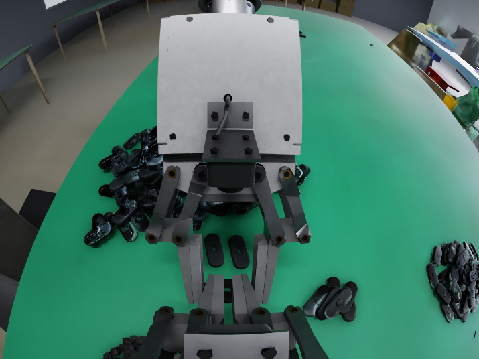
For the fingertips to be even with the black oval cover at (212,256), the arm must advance 9 centimeters.
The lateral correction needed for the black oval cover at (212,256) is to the left.
